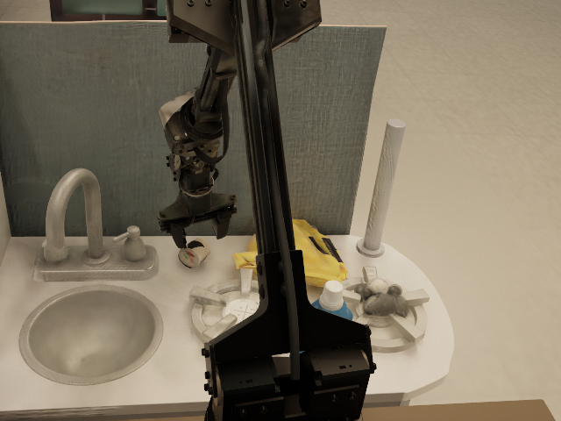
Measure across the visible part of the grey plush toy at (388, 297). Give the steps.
Physical size ≈ 5.8 cm
Edges: (360, 296), (405, 299)
Size in pixels = √((405 - 360)² + (299 - 296)²) = 45 px
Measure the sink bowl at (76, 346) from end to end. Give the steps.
Physical size ≈ 16.0 cm
Edges: (19, 347), (162, 323)
Size in pixels = √((162 - 19)² + (347 - 323)²) = 145 px
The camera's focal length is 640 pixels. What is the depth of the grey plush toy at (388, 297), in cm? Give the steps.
Distance from the camera = focal length × physical size / size in pixels = 640 × 5.8 / 45 = 82.5 cm
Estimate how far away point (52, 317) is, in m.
0.772
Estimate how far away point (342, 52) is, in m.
0.790
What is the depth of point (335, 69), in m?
0.801
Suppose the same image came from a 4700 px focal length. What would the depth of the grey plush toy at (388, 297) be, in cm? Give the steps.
Distance from the camera = focal length × physical size / size in pixels = 4700 × 5.8 / 45 = 605.8 cm
